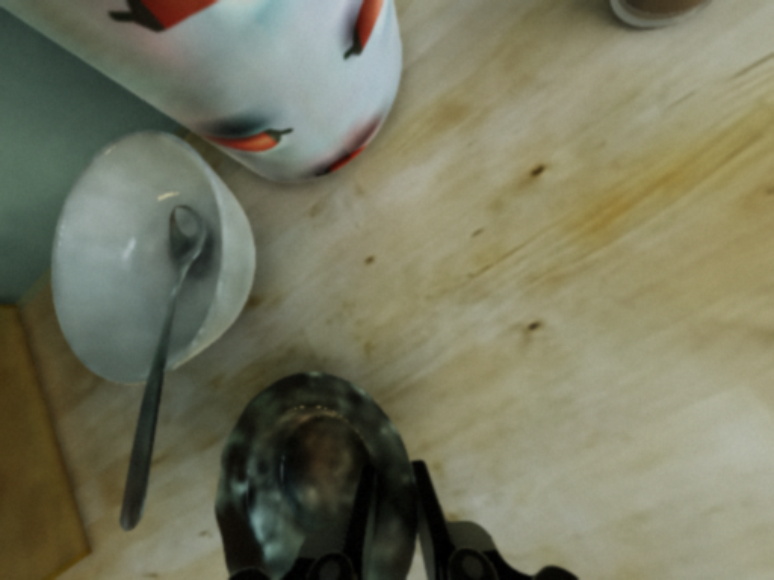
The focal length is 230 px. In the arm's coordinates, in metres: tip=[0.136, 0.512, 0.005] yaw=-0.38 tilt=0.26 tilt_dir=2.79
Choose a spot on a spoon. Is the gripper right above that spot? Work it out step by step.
Spoon: pixel (180, 245)
Where the gripper would land: (408, 436)
Offset right in the image: about -0.174 m
Offset up in the image: about 0.123 m
Image right, in the arm's axes = (cos(yaw), sin(yaw)) = (cos(-0.38), sin(-0.38)) = (0.929, -0.371)
Image up, in the arm's axes = (-sin(yaw), cos(yaw)) = (0.371, 0.929)
Move = offset right * image right + offset up * image up = -0.174 * (0.929, -0.371) + 0.123 * (0.371, 0.929) = (-0.116, 0.179) m
Goal = tip + move = (0.136, 0.512) + (-0.116, 0.179) = (0.020, 0.691) m
Length of the move = sqrt((-0.116)^2 + 0.179^2) = 0.213 m
Lined up (within 0.02 m)? 0.213 >= 0.02, so no
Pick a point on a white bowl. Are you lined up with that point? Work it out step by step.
White bowl: pixel (120, 228)
Where the gripper would land: (408, 436)
Offset right in the image: about -0.207 m
Offset up in the image: about 0.134 m
Image right, in the arm's axes = (cos(yaw), sin(yaw)) = (cos(-0.38), sin(-0.38)) = (0.929, -0.371)
Image up, in the arm's axes = (-sin(yaw), cos(yaw)) = (0.371, 0.929)
Move = offset right * image right + offset up * image up = -0.207 * (0.929, -0.371) + 0.134 * (0.371, 0.929) = (-0.143, 0.201) m
Goal = tip + move = (0.136, 0.512) + (-0.143, 0.201) = (-0.007, 0.713) m
Length of the move = sqrt((-0.143)^2 + 0.201^2) = 0.247 m
Lined up (within 0.02 m)? 0.247 >= 0.02, so no
